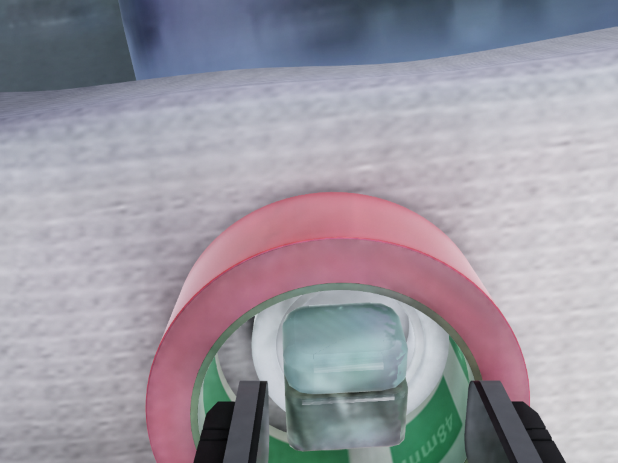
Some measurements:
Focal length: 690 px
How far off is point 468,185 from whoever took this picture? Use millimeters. Approximately 210mm.
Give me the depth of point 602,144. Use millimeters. Approximately 206mm.
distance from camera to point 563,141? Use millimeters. Approximately 205mm.
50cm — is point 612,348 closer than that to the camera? Yes.
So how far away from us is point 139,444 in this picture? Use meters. Approximately 0.238m.
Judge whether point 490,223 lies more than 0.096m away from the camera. Yes.
